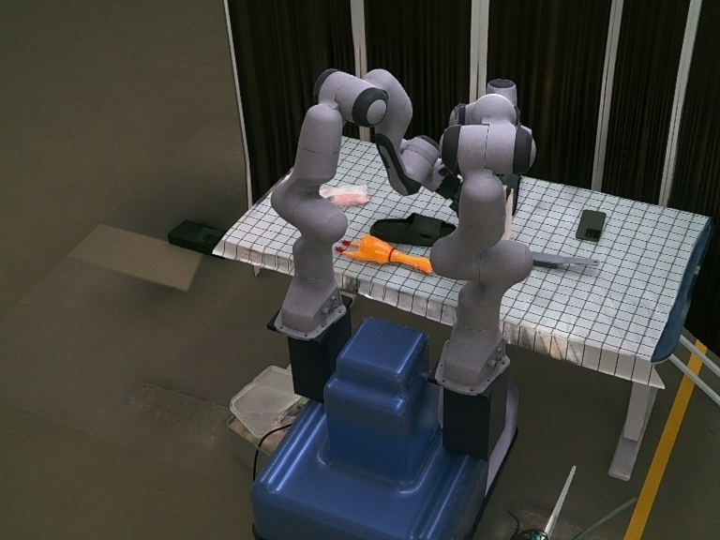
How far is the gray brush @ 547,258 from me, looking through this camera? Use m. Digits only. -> 3.03
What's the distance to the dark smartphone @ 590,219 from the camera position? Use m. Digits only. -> 3.20
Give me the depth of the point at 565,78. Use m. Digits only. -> 3.61
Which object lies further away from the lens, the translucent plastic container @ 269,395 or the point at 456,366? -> translucent plastic container @ 269,395
